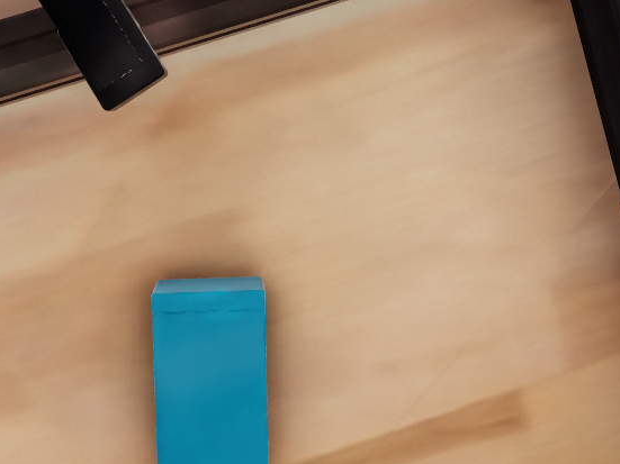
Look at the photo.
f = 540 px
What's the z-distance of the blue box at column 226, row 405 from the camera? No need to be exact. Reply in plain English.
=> Maybe 17 cm.
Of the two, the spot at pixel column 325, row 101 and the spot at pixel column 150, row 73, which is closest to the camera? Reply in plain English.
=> It looks like the spot at pixel column 150, row 73 is nearer.
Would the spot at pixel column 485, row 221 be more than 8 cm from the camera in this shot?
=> Yep.
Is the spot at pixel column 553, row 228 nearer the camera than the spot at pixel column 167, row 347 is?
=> Nope.
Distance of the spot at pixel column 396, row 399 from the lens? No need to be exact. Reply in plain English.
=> Roughly 19 cm from the viewpoint.
